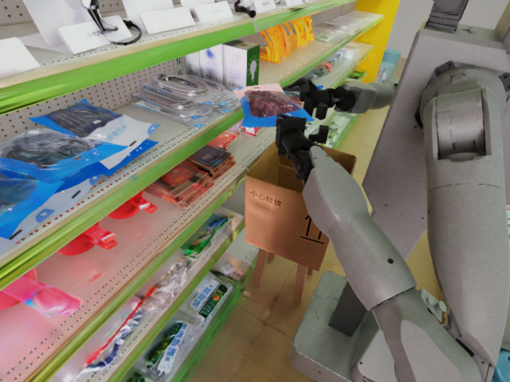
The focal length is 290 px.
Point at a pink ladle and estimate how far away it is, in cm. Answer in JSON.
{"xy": [20, 286], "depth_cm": 66.8}
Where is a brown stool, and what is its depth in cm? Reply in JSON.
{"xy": [304, 271], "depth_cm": 156.8}
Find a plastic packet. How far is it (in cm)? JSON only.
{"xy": [261, 113], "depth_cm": 79.7}
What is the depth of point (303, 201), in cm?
118.6
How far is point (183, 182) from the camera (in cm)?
115.1
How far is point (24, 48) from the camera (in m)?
0.47
